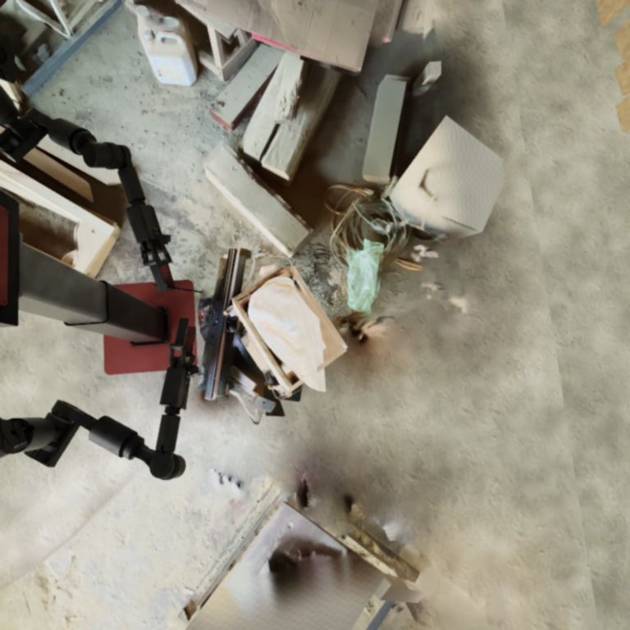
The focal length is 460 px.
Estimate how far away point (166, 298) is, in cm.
244.2
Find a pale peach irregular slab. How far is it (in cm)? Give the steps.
Location: (279, 327)
Edge pixels: (262, 285), (325, 381)
Size in pixels = sqrt((325 - 262)^2 + (381 - 285)^2) = 115 px
Actual size ≈ 28.8 cm
Depth = focal length * actual size / size in pixels = 460 * 28.8 / 115 = 115.2 cm
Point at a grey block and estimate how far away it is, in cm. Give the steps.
Location: (387, 143)
Edge pixels: (376, 182), (394, 80)
Size in pixels = sqrt((394 - 376)^2 + (182 - 80)^2) = 104 px
Actual size ≈ 58.7 cm
Depth = focal length * actual size / size in pixels = 460 * 58.7 / 104 = 259.6 cm
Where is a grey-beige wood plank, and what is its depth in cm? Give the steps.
Location: (242, 191)
Edge pixels: (211, 156), (300, 245)
Size in pixels = sqrt((300 - 211)^2 + (245 - 156)^2) = 126 px
Actual size ≈ 66.1 cm
Depth = focal length * actual size / size in pixels = 460 * 66.1 / 126 = 241.3 cm
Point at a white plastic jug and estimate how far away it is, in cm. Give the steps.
Location: (173, 68)
Edge pixels: (161, 31), (179, 84)
Size in pixels = sqrt((179 - 161)^2 + (84 - 31)^2) = 56 px
Actual size ≈ 30.6 cm
Depth = focal length * actual size / size in pixels = 460 * 30.6 / 56 = 251.4 cm
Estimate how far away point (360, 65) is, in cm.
215.1
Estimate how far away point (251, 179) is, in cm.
243.5
